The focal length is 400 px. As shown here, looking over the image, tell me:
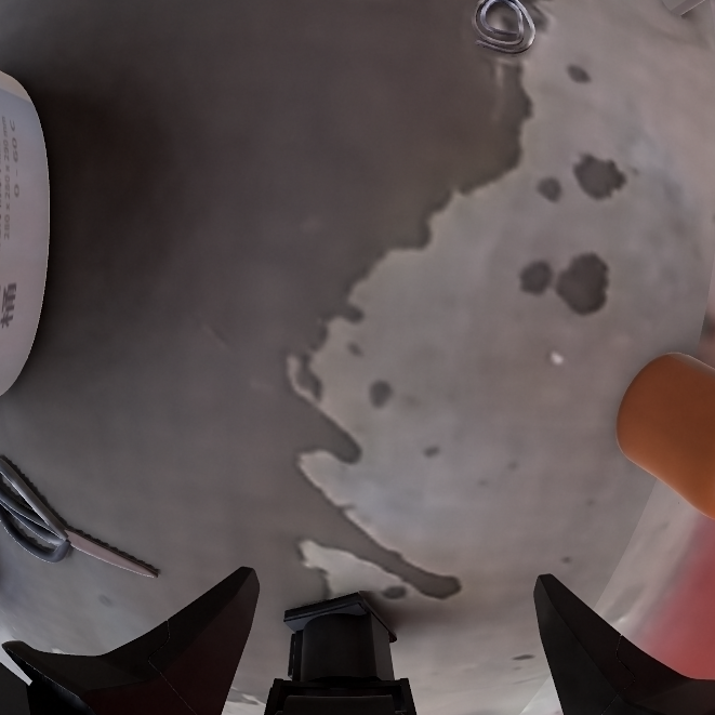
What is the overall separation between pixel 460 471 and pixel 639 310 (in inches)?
5.90

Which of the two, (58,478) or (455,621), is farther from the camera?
(455,621)

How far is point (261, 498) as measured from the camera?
233 mm

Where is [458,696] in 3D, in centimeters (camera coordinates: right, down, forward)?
(8.8, 37.2, 31.7)

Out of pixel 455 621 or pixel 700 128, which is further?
pixel 455 621

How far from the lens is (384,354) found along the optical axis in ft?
0.68

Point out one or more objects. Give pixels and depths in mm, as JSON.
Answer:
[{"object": "jar", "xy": [700, 458], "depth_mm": 145}, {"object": "scissors", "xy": [37, 515], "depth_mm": 238}]

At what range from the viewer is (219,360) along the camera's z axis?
20.9cm

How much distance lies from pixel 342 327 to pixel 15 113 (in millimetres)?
238

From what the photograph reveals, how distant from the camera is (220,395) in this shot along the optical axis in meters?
0.21

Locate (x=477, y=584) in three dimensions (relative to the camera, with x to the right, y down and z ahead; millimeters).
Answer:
(83, 174, 259)

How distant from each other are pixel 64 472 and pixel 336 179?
274 millimetres

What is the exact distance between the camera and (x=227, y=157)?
179 mm

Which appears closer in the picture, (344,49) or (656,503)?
(344,49)

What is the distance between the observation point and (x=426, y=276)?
0.20 meters

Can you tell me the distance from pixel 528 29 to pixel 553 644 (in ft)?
0.91

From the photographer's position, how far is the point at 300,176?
0.18m

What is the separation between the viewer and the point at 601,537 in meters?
0.25
